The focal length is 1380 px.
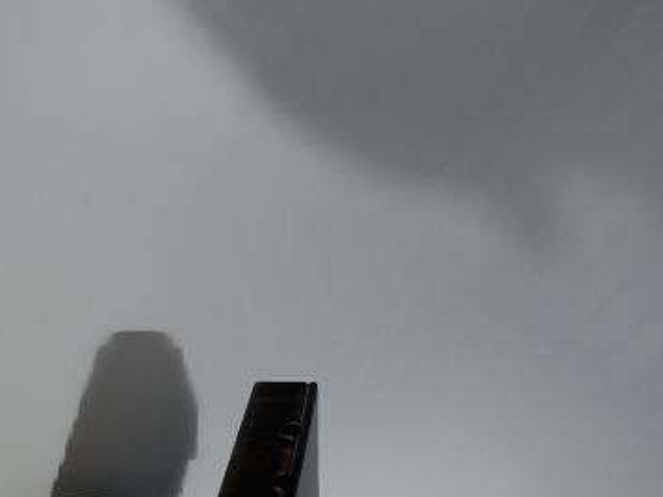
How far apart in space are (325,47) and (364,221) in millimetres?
47

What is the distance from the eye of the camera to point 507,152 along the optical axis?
35.4 centimetres

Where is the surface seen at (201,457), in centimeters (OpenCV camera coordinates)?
(-3.5, 5.6, 37.6)

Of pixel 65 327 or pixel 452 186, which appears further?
pixel 65 327

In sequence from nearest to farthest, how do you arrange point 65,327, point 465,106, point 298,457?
point 298,457 < point 465,106 < point 65,327

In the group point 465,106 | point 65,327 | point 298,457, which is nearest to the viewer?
point 298,457

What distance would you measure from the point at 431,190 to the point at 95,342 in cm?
10.2

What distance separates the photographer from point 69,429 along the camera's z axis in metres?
0.385

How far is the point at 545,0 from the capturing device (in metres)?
0.350

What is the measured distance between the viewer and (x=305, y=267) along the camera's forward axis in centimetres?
36.7

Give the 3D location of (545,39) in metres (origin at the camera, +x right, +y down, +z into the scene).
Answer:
(0.055, -0.054, 0.351)

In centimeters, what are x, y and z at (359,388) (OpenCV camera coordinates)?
(0.7, 3.7, 36.5)

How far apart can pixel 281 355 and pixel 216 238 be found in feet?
0.118

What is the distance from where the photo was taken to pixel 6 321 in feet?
1.273

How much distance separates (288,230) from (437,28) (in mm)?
66

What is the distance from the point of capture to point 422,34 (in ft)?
1.175

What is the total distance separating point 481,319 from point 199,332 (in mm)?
77

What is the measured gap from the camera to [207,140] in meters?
0.373

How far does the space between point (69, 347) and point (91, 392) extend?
1.4cm

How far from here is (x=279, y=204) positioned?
1.209ft

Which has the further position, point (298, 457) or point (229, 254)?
point (229, 254)

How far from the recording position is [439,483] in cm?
36.1
